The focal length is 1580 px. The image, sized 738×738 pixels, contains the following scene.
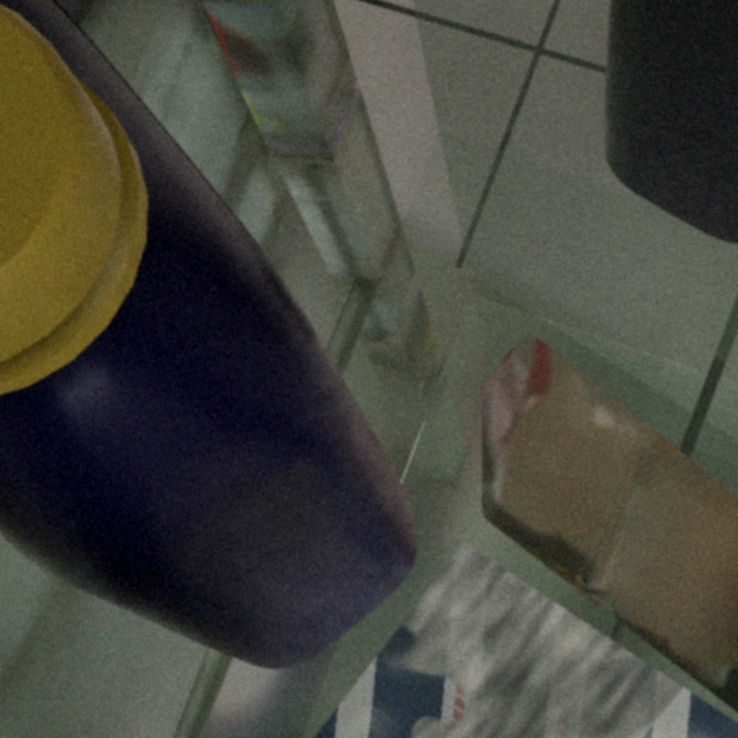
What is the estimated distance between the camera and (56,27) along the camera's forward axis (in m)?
0.239

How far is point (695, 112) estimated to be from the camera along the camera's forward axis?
323mm

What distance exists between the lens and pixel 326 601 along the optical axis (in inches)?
12.70

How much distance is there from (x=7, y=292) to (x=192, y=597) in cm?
9.9

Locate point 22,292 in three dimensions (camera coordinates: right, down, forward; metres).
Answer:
(-0.038, -0.008, 0.179)

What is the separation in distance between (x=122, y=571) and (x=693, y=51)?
0.488 feet

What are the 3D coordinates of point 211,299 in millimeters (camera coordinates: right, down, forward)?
(-21, -9, 218)

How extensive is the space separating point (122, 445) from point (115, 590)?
38mm

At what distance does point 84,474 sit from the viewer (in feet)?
0.703

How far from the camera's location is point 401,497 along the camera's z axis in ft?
1.115

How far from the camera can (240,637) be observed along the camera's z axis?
1.006 ft

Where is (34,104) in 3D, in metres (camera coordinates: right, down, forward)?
(-0.037, -0.029, 0.179)

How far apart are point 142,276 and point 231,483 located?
0.127 feet

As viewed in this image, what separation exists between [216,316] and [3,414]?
31mm

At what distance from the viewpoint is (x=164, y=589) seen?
250mm

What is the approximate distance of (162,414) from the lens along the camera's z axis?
21.3 cm

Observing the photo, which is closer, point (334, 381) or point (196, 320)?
point (196, 320)

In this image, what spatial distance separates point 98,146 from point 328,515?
0.107 meters

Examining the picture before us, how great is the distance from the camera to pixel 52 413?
0.207 m
